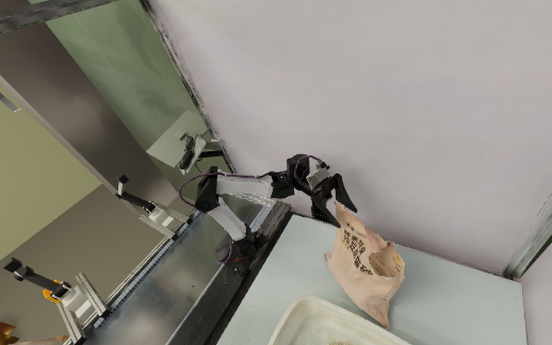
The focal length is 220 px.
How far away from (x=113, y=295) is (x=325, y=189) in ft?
3.420

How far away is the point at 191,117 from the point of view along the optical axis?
1.156 m

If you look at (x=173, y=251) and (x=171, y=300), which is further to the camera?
(x=173, y=251)

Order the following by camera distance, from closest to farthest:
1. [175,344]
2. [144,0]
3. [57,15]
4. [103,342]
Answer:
[57,15], [144,0], [175,344], [103,342]

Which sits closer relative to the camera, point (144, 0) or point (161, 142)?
point (144, 0)

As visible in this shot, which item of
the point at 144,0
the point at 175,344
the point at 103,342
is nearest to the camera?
the point at 144,0

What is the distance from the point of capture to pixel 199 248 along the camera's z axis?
1022 mm

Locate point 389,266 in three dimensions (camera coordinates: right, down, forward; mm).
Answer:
(319, 271, 660)

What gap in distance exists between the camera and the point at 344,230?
2.290 feet

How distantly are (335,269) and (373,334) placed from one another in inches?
7.16

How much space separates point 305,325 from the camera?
0.687m

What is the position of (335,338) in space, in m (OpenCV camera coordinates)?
(0.167, 0.486, 0.654)

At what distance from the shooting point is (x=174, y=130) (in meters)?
1.113

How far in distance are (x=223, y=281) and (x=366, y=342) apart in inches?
20.56

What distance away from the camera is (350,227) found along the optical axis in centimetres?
66.5

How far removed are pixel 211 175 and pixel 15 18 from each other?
0.567 meters

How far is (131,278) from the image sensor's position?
94.6 centimetres

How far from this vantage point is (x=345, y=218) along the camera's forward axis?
2.205ft

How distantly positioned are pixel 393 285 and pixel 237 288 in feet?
1.771

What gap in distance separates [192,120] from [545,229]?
4.233ft

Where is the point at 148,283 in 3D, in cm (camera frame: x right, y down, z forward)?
(-59.8, 51.7, 94.1)

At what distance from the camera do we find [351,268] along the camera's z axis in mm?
656

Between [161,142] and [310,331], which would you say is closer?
[310,331]
